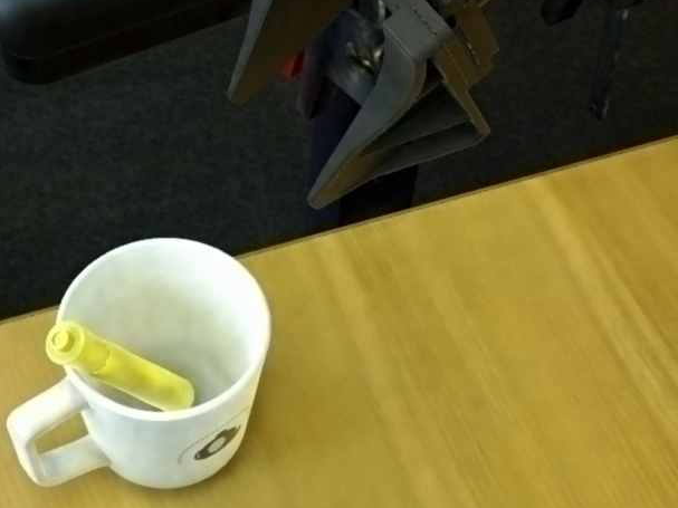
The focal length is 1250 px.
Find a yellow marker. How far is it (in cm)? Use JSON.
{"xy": [129, 365], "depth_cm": 55.6}
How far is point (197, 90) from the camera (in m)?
1.80
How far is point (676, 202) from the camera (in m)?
0.73
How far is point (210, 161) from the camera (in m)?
1.71
